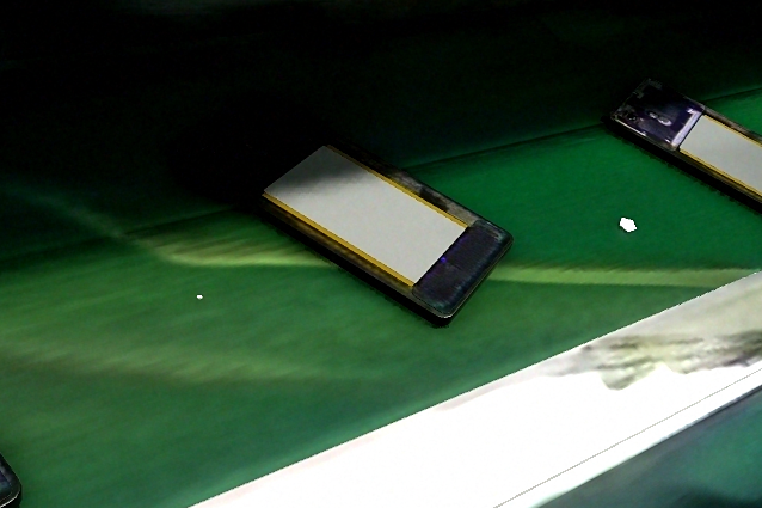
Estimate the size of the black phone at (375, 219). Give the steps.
Actual size ≈ 16.0 cm
Endpoints: (219, 123), (481, 284)
Size in pixels = √((481 − 219)² + (284 − 123)²) = 308 px
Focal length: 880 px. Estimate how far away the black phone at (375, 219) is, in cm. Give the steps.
Distance = focal length × actual size ÷ size in pixels = 880 × 16.0 ÷ 308 = 45.7 cm
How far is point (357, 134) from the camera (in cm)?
49.4
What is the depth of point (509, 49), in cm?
60.5
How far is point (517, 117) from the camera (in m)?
0.548
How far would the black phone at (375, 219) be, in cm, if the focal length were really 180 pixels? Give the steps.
Distance = focal length × actual size ÷ size in pixels = 180 × 16.0 ÷ 308 = 9.4 cm
